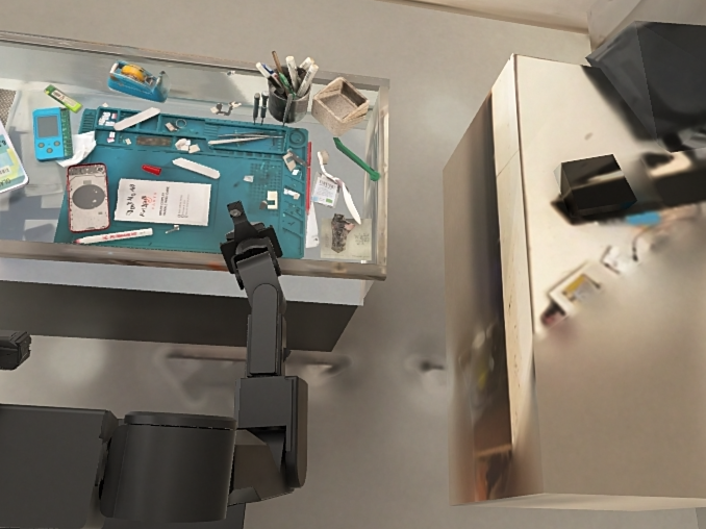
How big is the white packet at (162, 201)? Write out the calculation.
Real span ≈ 17.4 cm
Edges: (117, 199), (209, 205)
Span in pixels = √((209 − 117)² + (205 − 199)²) = 92 px
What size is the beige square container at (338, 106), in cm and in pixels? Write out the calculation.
Real span ≈ 11.3 cm
Edges: (320, 90), (358, 123)
Span in pixels = √((358 − 320)² + (123 − 90)²) = 50 px
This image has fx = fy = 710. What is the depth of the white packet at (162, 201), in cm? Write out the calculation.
Distance = focal length × real span / span in pixels = 710 × 17.4 / 92 = 134.3 cm
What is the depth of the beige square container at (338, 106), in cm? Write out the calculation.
Distance = focal length × real span / span in pixels = 710 × 11.3 / 50 = 160.5 cm
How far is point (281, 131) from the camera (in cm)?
155.5
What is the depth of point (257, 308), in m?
1.17
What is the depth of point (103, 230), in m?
1.38
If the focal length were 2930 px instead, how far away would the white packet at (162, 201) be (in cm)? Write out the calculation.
Distance = focal length × real span / span in pixels = 2930 × 17.4 / 92 = 554.2 cm
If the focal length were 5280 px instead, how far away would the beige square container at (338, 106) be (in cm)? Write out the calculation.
Distance = focal length × real span / span in pixels = 5280 × 11.3 / 50 = 1193.3 cm
